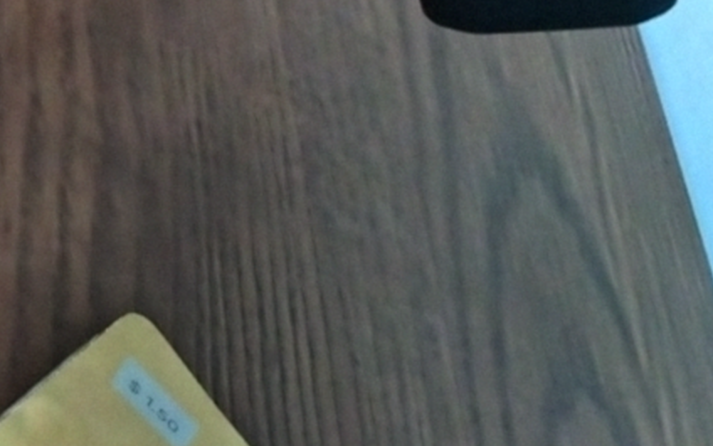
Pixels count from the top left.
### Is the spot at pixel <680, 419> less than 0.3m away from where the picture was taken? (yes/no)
No

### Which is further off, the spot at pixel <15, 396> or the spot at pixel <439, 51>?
The spot at pixel <439, 51>

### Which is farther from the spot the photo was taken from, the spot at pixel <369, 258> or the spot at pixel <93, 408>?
The spot at pixel <369, 258>

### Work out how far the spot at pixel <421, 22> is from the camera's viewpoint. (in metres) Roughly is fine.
0.65m

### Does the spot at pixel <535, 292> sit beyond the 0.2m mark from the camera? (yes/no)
Yes

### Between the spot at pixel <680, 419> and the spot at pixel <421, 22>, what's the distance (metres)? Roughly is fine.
0.15m

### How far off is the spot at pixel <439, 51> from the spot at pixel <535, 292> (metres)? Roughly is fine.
0.09m

